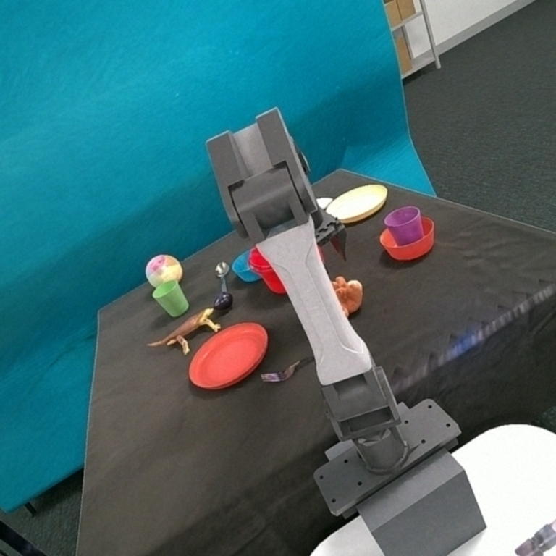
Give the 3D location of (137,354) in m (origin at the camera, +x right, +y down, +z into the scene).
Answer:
(-0.362, 0.196, 1.157)

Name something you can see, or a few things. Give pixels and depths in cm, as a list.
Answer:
- yellow plate [347,208]: 131.1 cm
- green cup [174,300]: 119.5 cm
- red plate [218,368]: 94.8 cm
- red bowl [425,247]: 94.8 cm

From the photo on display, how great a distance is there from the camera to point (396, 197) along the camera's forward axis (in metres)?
1.239

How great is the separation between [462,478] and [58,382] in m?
1.435

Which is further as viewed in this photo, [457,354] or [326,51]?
[326,51]

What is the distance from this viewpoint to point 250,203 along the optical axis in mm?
481

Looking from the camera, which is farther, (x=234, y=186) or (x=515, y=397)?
(x=515, y=397)

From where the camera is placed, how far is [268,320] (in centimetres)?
102.0

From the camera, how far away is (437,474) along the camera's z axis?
569 millimetres

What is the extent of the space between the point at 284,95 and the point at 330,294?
1.100 m

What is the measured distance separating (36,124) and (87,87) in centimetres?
17.4

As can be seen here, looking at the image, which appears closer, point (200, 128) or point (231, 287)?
point (231, 287)

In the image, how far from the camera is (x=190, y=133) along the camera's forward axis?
1381mm

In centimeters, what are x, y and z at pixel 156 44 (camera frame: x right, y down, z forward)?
(-34.3, -65.7, 126.6)

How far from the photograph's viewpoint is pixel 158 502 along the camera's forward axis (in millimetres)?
728

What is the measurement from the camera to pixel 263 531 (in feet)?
2.372

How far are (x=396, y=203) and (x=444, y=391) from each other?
0.609 m

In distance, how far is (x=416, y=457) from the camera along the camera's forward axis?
579 millimetres
